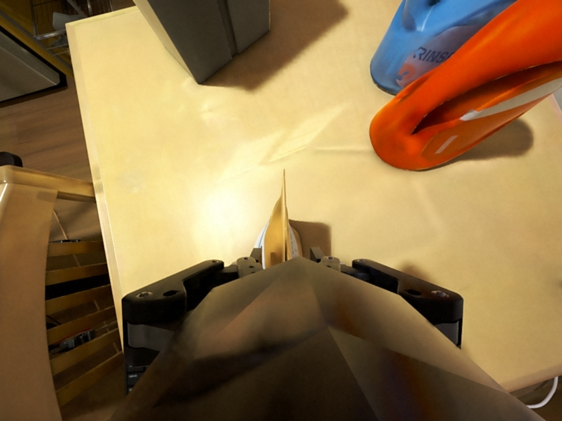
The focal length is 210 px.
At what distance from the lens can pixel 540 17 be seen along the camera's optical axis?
17.7 cm

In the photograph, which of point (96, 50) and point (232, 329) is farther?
point (96, 50)

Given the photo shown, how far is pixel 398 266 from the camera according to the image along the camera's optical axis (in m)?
0.366

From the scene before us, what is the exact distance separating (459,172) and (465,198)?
4.8cm

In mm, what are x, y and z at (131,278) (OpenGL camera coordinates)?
(-260, -118, -367)

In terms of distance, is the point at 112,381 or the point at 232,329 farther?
the point at 112,381

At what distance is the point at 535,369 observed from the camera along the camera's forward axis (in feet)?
1.129

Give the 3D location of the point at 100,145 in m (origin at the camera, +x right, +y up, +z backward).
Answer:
(-0.341, 0.123, -0.399)

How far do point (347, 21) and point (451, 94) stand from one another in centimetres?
32.7

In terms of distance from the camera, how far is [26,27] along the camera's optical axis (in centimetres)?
105.5

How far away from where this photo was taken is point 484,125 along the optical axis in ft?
0.942

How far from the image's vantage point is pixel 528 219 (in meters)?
0.376

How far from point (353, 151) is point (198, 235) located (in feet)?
1.060

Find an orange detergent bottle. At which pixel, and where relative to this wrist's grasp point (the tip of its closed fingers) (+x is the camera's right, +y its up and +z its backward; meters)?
(455,116), offset (0.222, 0.165, -0.089)

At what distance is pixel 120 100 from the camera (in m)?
0.410

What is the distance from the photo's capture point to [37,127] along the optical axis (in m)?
1.232

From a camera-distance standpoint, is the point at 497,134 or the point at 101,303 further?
the point at 101,303
